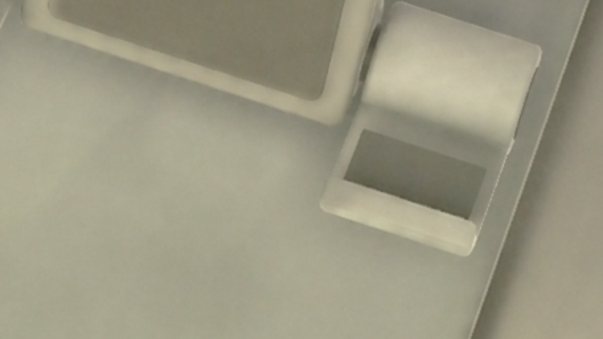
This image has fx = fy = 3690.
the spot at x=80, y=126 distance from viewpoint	0.396 m
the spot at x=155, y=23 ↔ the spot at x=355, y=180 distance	0.025 m
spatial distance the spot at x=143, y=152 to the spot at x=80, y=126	0.007 m
